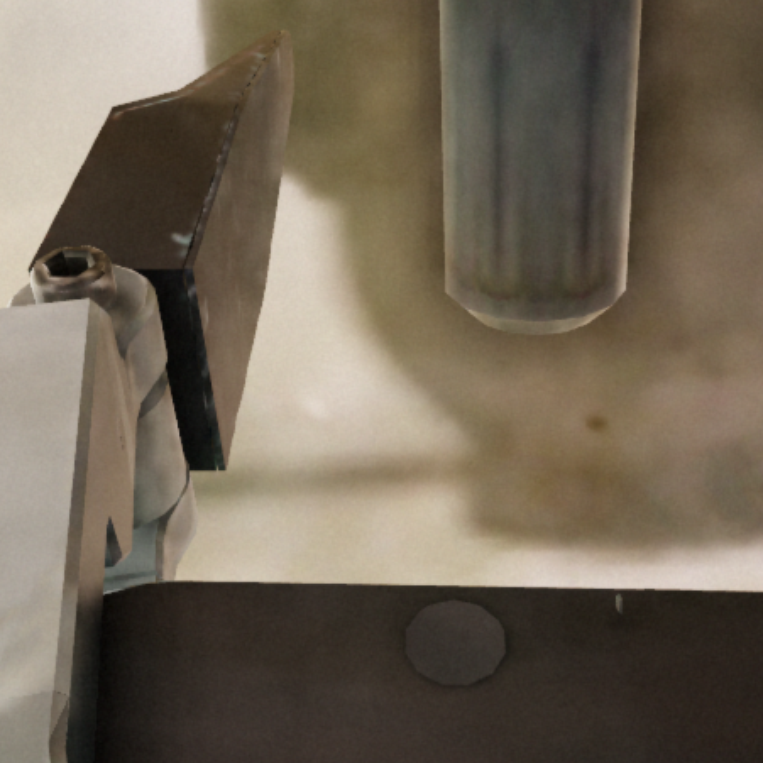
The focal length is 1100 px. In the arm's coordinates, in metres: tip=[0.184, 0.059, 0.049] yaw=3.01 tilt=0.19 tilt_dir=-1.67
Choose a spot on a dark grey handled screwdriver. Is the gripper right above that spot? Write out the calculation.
Dark grey handled screwdriver: at (526, 9)
Going straight down, the gripper lands at: (526, 34)
Error right in the image: about 0.000 m
Error up in the image: about 0.003 m
Image right, in the arm's axes = (cos(yaw), sin(yaw)) = (cos(3.01), sin(3.01)) = (-0.991, 0.131)
Image up, in the arm's axes = (-sin(yaw), cos(yaw)) = (-0.131, -0.991)
Move = error right * image right + error up * image up = 0.000 * (-0.991, 0.131) + 0.003 * (-0.131, -0.991) = (0.000, -0.003) m
Target = tip + move = (0.184, 0.059) + (0.000, -0.003) = (0.184, 0.056) m
Length of the move = sqrt(0.000^2 + (-0.003)^2) = 0.003 m
Lined up (within 0.02 m)? 0.003 < 0.02, so yes
